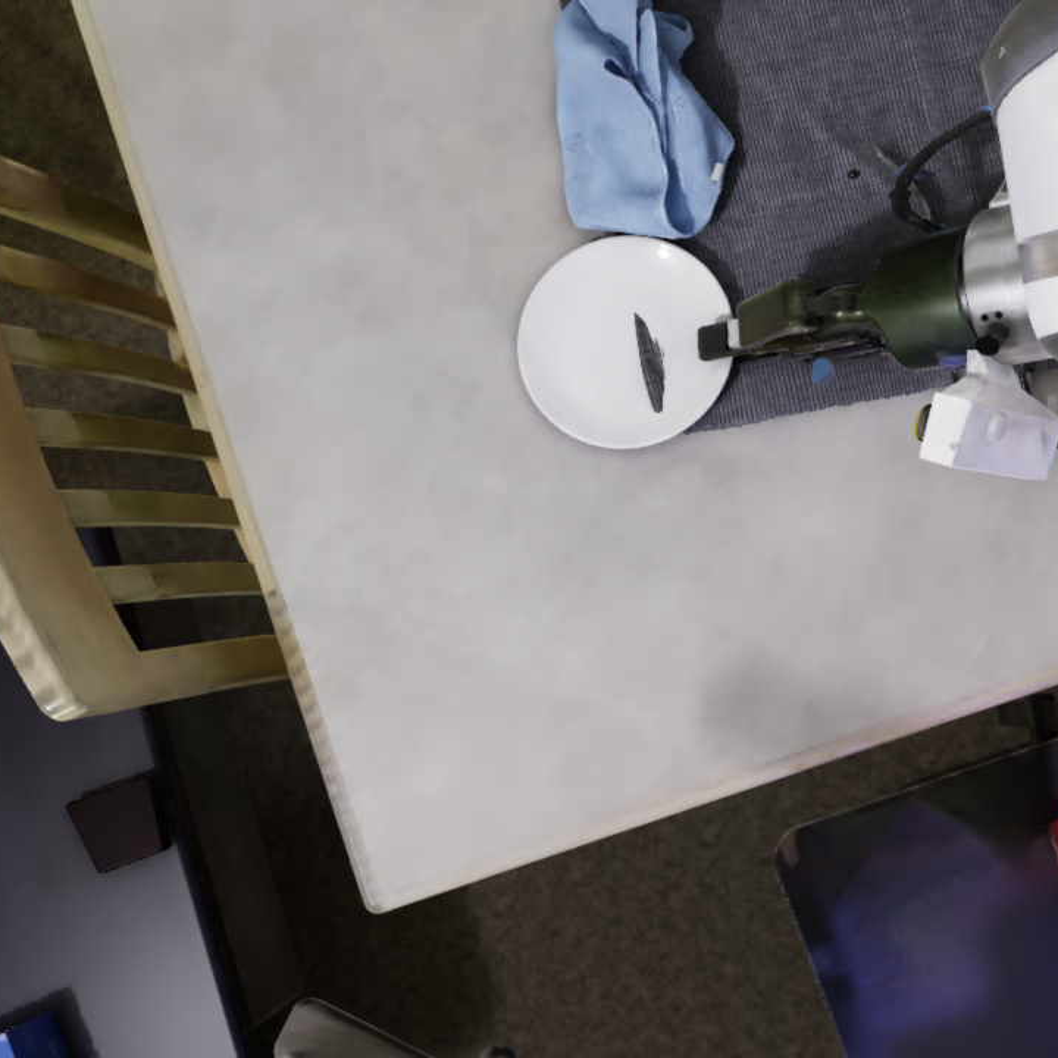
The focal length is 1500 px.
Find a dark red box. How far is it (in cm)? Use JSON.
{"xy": [134, 822], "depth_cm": 129.4}
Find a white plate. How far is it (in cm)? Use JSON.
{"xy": [578, 382], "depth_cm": 97.9}
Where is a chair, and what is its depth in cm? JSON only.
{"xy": [9, 548], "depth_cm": 90.7}
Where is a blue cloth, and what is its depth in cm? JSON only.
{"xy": [645, 165], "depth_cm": 95.8}
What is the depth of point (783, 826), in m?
1.655
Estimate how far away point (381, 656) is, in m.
0.986
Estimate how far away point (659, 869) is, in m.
1.672
